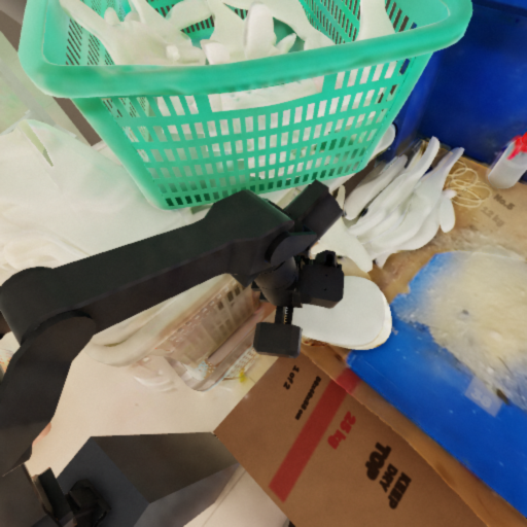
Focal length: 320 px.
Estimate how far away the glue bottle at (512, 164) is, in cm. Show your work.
Physical size ≈ 4.5 cm
Edge pixels: (501, 157), (523, 172)
Apparent size = sqrt((523 - 501)^2 + (172 - 157)^2) = 27 px
Distance = focal length * physical size / apparent size = 320 * 4.5 / 27 = 53.3 cm
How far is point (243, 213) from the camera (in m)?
0.286
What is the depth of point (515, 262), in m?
0.531
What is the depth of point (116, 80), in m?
0.245
